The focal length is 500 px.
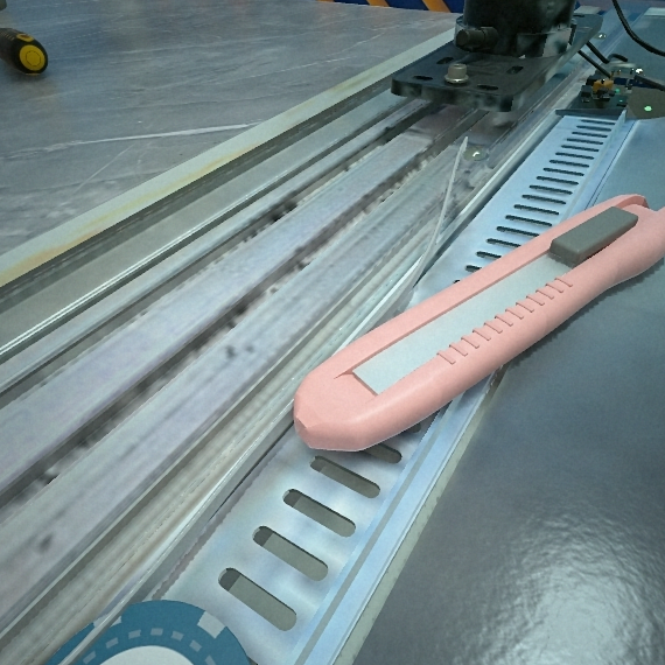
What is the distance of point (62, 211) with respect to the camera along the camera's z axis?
0.718 ft

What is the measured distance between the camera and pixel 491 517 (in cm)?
10.7

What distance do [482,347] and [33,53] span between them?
396 mm

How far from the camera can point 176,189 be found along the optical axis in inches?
10.11

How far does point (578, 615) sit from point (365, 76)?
1.203 ft

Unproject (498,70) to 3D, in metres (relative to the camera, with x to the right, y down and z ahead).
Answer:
(0.091, -0.143, 0.278)

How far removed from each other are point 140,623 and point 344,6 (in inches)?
24.73

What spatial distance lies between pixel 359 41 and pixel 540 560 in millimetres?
446

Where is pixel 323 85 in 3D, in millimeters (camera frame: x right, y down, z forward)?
(-6, -168, 343)

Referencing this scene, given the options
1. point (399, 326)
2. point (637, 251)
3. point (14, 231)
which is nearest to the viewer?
point (399, 326)

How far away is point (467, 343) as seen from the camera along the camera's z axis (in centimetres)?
12.5

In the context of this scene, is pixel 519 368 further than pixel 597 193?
No

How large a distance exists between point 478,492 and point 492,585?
0.065ft

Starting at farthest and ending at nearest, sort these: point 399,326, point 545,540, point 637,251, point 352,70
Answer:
point 352,70, point 637,251, point 399,326, point 545,540

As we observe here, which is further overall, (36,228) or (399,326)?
(36,228)

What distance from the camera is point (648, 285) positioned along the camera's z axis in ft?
0.541

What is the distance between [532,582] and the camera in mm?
97

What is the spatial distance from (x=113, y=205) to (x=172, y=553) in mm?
181

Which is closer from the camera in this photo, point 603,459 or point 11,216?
point 603,459

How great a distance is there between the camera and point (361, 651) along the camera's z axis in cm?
8.9

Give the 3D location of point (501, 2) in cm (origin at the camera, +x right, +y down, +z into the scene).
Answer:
(9.4, -18.4, 28.4)

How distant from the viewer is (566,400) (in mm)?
130

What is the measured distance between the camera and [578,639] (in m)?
0.089
